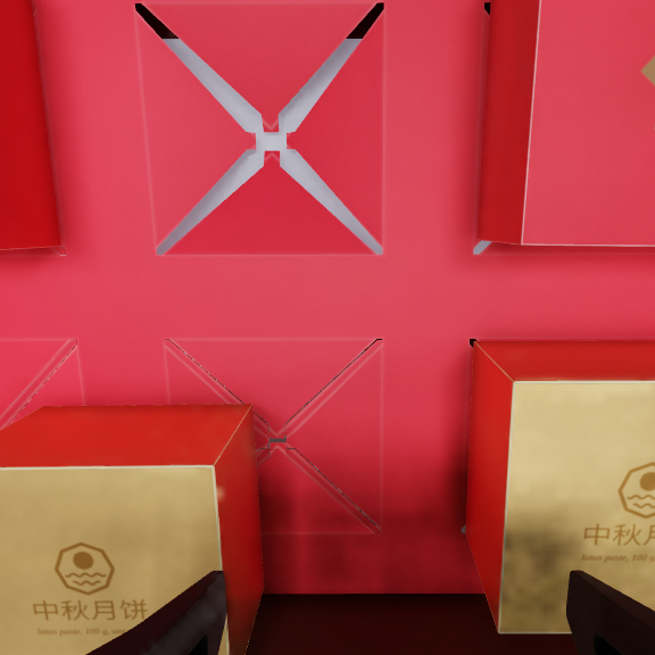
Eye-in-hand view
The left-right offset of the red sheet @ (307,412) with respect to the end effector is 0.03 m to the left.
Measured along the approach axis, the fingertips are short of the surface at (550,636) by 0.04 m.
The gripper is lined up with the surface at (11,83) once it moves 0.12 m to the left and 0.14 m up.
